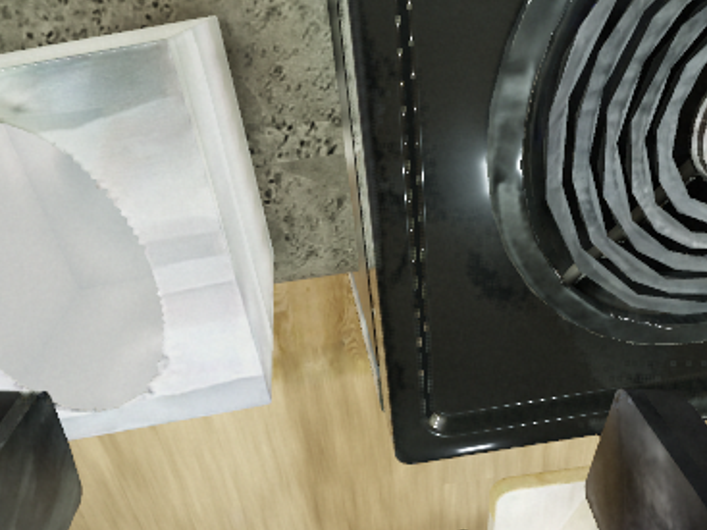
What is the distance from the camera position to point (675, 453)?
0.06 metres

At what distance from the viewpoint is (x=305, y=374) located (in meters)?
1.38

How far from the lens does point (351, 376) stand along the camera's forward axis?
1.40m

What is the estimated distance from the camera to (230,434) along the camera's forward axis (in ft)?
4.71

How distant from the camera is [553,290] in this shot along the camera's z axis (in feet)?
0.89

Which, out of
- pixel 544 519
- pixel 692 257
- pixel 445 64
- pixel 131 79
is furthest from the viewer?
pixel 544 519

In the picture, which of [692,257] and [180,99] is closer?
[180,99]

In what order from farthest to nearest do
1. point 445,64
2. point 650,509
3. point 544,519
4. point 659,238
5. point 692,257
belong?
point 544,519, point 659,238, point 692,257, point 445,64, point 650,509

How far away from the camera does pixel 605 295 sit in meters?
0.29

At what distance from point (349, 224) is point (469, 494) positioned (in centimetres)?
156.3

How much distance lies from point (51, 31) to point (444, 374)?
247 millimetres

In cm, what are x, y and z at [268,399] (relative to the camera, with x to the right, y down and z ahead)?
(-3.0, 4.9, 19.2)

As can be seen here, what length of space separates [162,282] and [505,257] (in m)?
0.16

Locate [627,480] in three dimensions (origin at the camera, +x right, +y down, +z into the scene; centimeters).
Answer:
(3.5, 2.8, 6.9)

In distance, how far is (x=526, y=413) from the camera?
305 mm

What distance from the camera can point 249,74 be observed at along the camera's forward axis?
26.8 cm

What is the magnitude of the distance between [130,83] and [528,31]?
0.493 feet

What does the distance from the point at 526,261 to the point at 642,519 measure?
0.20 metres

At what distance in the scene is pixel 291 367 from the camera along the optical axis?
4.479 ft

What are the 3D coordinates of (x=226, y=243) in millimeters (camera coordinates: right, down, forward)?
(-38, -6, 166)

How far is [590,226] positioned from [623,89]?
57 millimetres

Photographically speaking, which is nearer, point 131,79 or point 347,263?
point 131,79

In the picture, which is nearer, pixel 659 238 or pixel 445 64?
pixel 445 64
